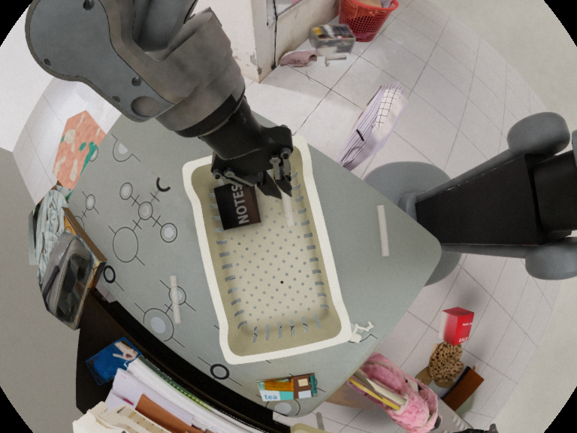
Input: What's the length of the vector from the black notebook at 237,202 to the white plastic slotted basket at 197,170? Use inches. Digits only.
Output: 3.4
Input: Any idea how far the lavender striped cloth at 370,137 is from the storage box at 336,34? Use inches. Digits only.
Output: 30.4
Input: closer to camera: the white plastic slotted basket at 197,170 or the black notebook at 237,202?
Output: white plastic slotted basket
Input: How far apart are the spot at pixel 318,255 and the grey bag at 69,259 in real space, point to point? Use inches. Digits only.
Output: 20.9
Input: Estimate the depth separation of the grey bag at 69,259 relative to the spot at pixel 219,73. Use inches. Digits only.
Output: 8.7
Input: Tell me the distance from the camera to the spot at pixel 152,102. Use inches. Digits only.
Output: 3.6
